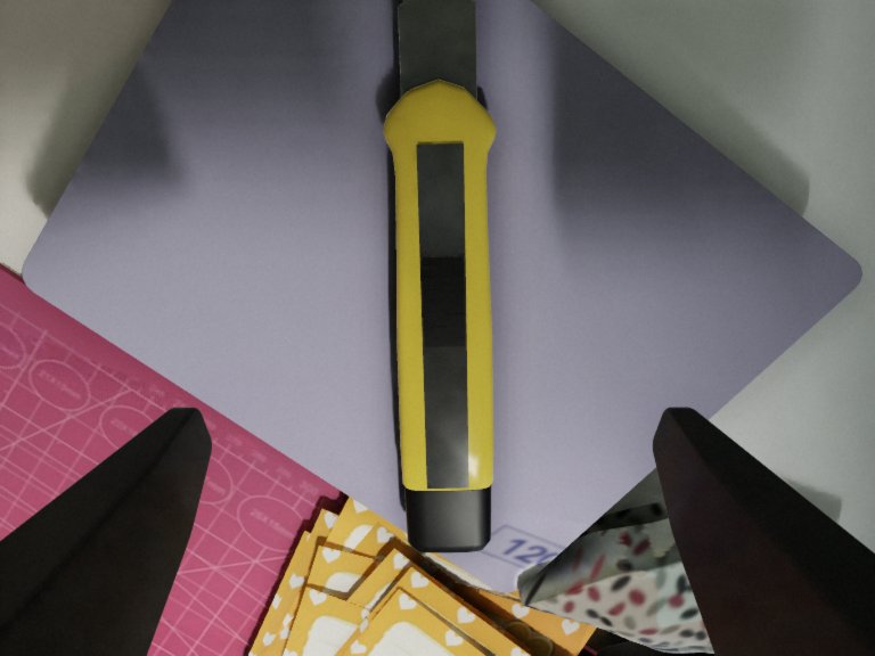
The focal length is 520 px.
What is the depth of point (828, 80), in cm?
15.7
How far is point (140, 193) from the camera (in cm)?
13.5
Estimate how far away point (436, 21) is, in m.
0.120
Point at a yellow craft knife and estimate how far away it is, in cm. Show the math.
Location: (450, 125)
Endpoints: (396, 245), (488, 245)
Span in the image = 488 - 396 = 92 px
True span: about 2.2 cm
Distance = focal length * true span / span in the image = 520 * 2.2 / 92 = 12.4 cm
